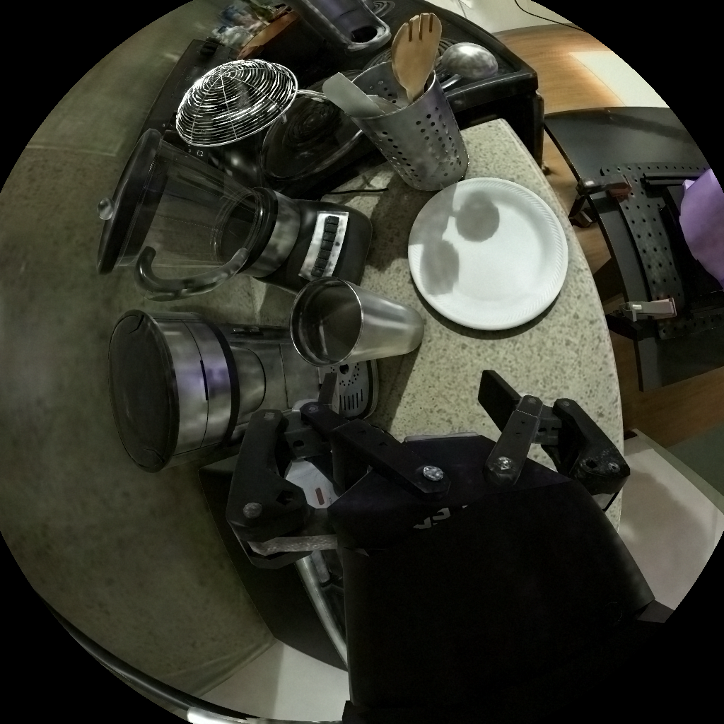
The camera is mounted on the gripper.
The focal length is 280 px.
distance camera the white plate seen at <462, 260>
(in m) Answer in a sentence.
The camera sees the white plate seen at <462, 260> at a depth of 0.345 m.

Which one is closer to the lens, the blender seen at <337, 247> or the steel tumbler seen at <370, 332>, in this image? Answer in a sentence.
Of the two, the blender seen at <337, 247> and the steel tumbler seen at <370, 332>, the one nearest the camera is the steel tumbler.

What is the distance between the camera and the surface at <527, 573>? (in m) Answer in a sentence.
In this image, the depth of the surface at <527, 573> is roughly 0.026 m.

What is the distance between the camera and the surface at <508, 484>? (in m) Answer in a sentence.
Along the camera's viewing axis, the surface at <508, 484> is 0.069 m out.

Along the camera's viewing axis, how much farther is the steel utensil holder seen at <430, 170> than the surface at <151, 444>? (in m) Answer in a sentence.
From the viewpoint, the steel utensil holder seen at <430, 170> is farther than the surface at <151, 444> by approximately 0.128 m.

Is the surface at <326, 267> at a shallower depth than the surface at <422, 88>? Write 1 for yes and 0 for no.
0

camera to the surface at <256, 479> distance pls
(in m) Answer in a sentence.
The camera is separated from the surface at <256, 479> by 0.073 m.

